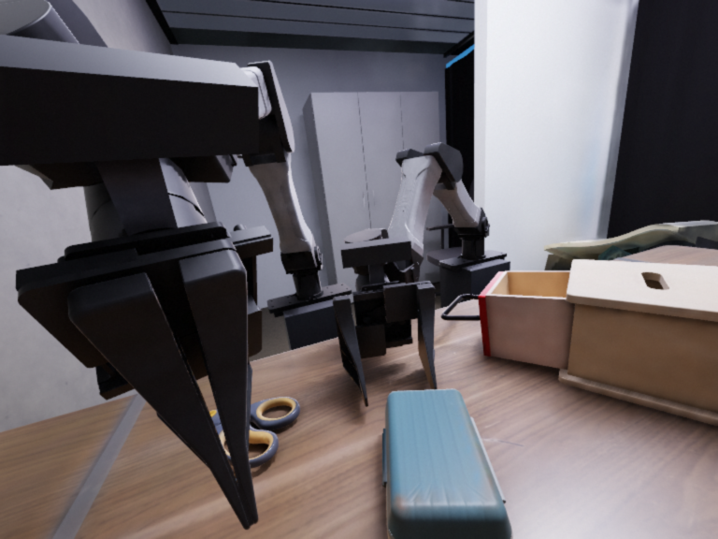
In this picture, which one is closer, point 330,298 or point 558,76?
point 330,298

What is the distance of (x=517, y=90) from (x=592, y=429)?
5.445 feet

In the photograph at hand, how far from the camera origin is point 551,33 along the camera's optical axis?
139.6 centimetres

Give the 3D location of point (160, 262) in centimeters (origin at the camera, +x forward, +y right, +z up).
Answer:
(9.6, -6.9, 0.2)

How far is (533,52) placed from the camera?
138.7 cm

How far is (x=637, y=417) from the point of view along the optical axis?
273 mm

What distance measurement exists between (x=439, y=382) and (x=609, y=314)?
0.194 meters

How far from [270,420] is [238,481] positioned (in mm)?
204

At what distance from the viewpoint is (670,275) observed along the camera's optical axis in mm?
314

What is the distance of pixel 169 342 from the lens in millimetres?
101

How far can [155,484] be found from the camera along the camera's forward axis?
0.262m

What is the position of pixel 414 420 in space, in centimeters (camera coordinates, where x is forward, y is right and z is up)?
(24.0, 4.8, -13.0)

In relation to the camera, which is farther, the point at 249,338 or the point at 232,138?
the point at 249,338

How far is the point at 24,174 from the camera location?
56.0 cm

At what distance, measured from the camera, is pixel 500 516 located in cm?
16.9

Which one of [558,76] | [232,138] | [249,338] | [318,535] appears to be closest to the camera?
[232,138]

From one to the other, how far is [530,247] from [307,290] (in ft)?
5.146
